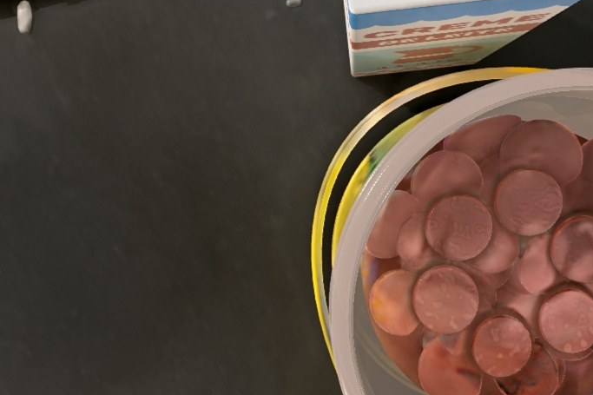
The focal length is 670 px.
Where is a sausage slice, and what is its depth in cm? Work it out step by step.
Location: (450, 286)
Opposite edges: (430, 269), (460, 329)
Apparent size = √((460 − 430)² + (329 − 269)²) = 67 px
Real size ≈ 3.5 cm
Distance = focal length × real size / apparent size = 670 × 3.5 / 67 = 35.0 cm
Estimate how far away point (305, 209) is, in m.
0.415
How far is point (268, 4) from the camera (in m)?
0.409
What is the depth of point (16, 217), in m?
0.414
